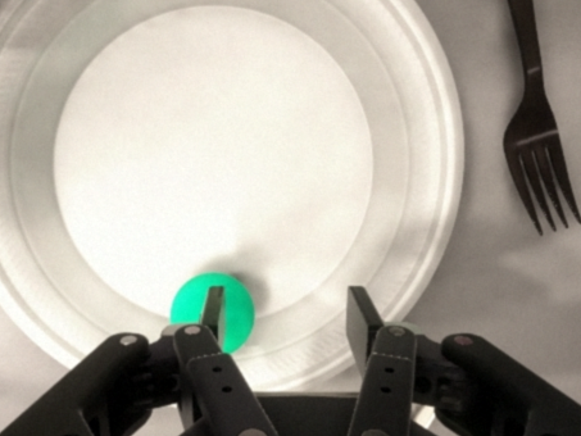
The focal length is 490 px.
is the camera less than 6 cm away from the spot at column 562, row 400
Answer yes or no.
No
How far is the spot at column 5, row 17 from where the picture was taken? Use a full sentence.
From the lens, the spot at column 5, row 17 is about 18.6 cm away.
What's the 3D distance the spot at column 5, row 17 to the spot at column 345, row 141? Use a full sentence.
Between the spot at column 5, row 17 and the spot at column 345, row 141, the distance is 15.4 cm.
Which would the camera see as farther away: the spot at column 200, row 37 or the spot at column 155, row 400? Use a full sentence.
Comparing the spot at column 155, row 400 and the spot at column 200, row 37, the more distant object is the spot at column 200, row 37.
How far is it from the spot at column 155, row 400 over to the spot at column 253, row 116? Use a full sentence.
The distance from the spot at column 155, row 400 to the spot at column 253, row 116 is 13.6 cm.
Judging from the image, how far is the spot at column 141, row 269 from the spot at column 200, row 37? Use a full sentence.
As the crow flies, the spot at column 141, row 269 to the spot at column 200, row 37 is 11.6 cm.
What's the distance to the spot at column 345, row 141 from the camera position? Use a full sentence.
Looking through the camera, the spot at column 345, row 141 is about 23.8 cm away.
